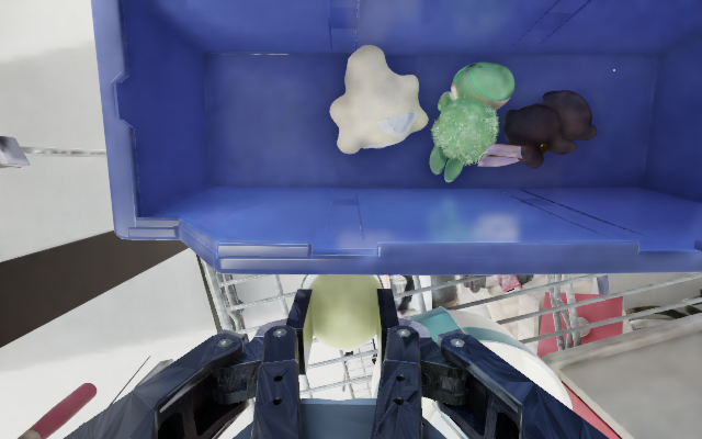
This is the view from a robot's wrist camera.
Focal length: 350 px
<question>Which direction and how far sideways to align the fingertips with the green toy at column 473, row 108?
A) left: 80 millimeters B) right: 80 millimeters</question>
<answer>B) right: 80 millimeters</answer>
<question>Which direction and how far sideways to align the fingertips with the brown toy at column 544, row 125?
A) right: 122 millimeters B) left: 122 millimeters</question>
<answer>A) right: 122 millimeters</answer>
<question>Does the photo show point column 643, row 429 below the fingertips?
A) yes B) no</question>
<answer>A) yes</answer>
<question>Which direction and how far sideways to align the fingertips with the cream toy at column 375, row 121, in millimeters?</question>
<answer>Right: 18 millimeters.</answer>
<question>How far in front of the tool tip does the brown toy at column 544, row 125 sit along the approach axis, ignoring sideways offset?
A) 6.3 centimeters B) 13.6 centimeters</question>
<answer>A) 6.3 centimeters</answer>
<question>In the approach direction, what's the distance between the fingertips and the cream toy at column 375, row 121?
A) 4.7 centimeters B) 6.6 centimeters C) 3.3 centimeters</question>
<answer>B) 6.6 centimeters</answer>
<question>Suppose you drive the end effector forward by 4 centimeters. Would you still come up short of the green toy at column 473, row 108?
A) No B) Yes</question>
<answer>B) Yes</answer>
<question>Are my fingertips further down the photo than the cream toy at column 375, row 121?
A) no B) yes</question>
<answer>B) yes</answer>
